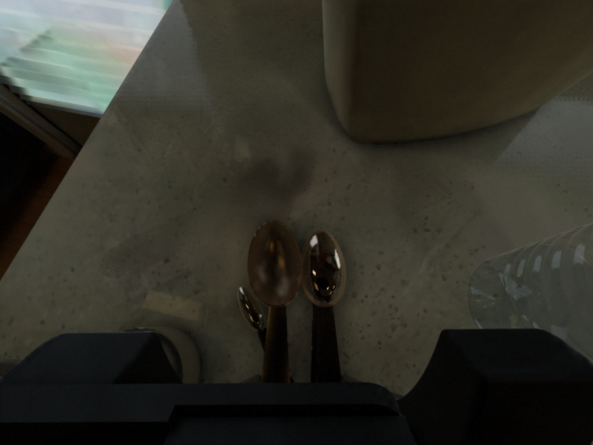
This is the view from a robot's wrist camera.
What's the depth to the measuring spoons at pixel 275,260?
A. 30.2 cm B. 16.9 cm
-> B. 16.9 cm
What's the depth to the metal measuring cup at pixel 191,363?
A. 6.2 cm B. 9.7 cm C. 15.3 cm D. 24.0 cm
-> C. 15.3 cm
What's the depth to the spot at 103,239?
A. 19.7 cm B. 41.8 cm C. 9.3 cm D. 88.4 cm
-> A. 19.7 cm
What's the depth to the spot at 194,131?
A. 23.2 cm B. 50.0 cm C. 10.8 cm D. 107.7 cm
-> A. 23.2 cm
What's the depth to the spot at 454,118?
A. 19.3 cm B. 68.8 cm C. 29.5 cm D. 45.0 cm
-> A. 19.3 cm
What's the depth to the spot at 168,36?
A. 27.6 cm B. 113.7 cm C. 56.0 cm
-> A. 27.6 cm
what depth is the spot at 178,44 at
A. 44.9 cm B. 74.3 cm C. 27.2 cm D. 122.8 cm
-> C. 27.2 cm
